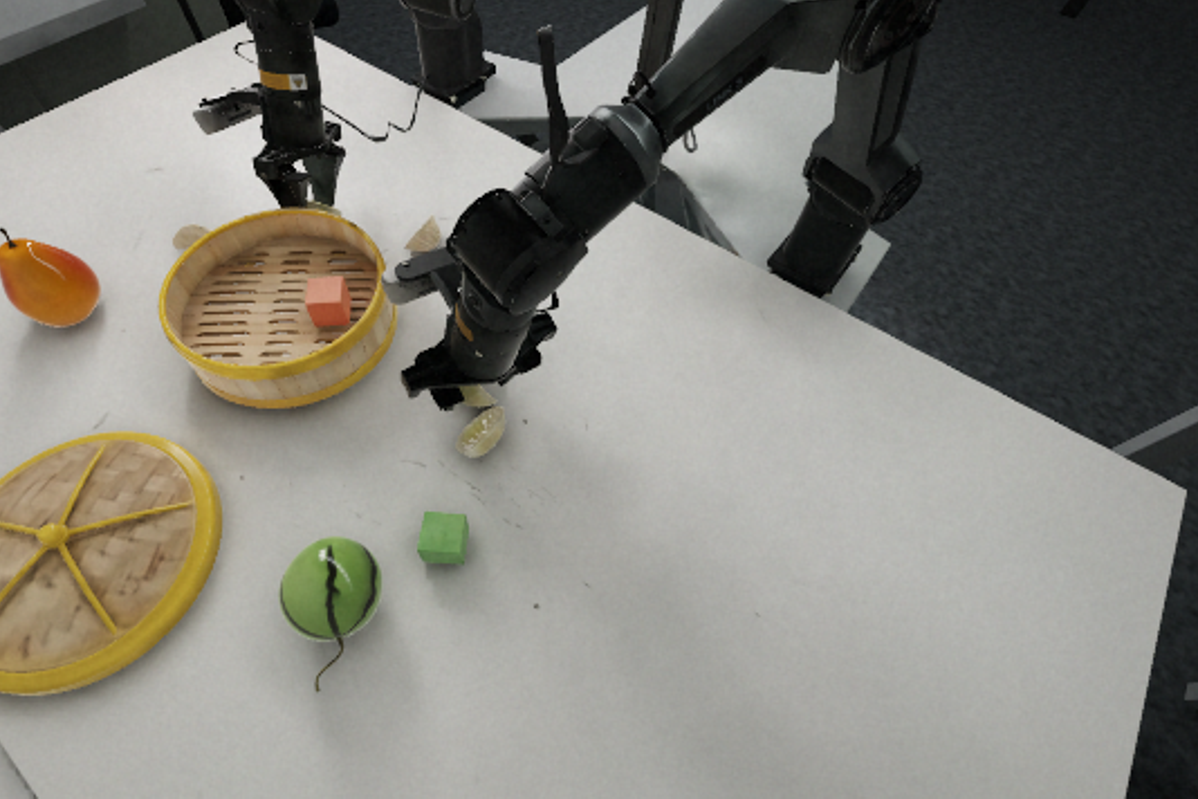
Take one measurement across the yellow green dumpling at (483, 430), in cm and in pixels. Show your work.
Physical size ≈ 5.6 cm
Opposite edges: (462, 452), (504, 410)
Size in pixels = √((504 - 462)² + (452 - 410)²) = 59 px
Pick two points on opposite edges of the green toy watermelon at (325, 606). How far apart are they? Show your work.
Physical size ≈ 6.8 cm
Opposite edges: (282, 576), (358, 630)
Size in pixels = √((358 - 282)² + (630 - 576)²) = 93 px
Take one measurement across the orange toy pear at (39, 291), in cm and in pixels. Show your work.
Physical size ≈ 7.7 cm
Opposite edges: (30, 318), (55, 246)
Size in pixels = √((55 - 30)² + (318 - 246)²) = 76 px
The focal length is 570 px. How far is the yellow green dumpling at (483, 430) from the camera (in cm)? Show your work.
Depth = focal length · physical size / size in pixels = 570 · 5.6 / 59 = 54.1 cm
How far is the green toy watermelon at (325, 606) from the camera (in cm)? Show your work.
Depth = focal length · physical size / size in pixels = 570 · 6.8 / 93 = 41.7 cm
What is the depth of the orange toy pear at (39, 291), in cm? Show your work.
Depth = focal length · physical size / size in pixels = 570 · 7.7 / 76 = 57.8 cm
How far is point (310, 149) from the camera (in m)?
0.611
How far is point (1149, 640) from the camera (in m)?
0.467
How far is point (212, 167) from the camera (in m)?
0.759
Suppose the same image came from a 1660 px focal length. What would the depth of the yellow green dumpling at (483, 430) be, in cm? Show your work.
Depth = focal length · physical size / size in pixels = 1660 · 5.6 / 59 = 157.6 cm
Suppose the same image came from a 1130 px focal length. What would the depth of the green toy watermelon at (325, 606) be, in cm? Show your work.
Depth = focal length · physical size / size in pixels = 1130 · 6.8 / 93 = 82.6 cm
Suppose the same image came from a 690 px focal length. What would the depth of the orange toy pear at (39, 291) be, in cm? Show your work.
Depth = focal length · physical size / size in pixels = 690 · 7.7 / 76 = 69.9 cm
